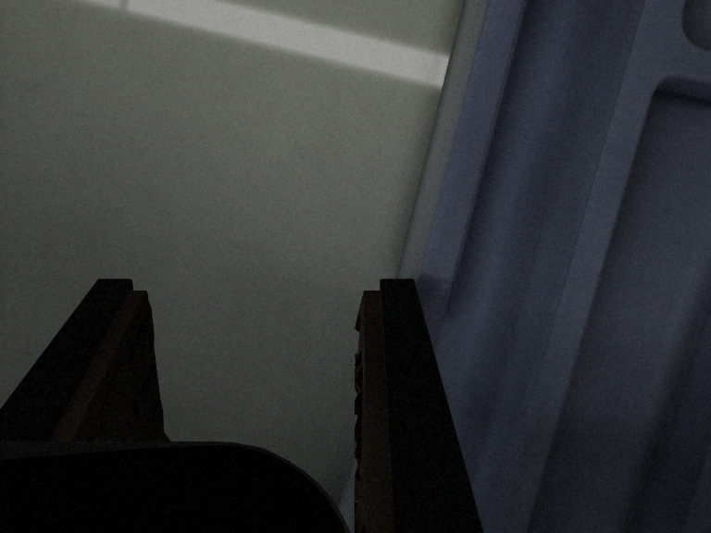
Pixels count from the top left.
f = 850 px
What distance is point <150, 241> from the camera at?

23.6 cm

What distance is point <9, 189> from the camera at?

23.3 cm

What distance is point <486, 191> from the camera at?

23.1 cm

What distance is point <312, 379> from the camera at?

24.4 cm

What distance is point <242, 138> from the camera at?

23.1 cm

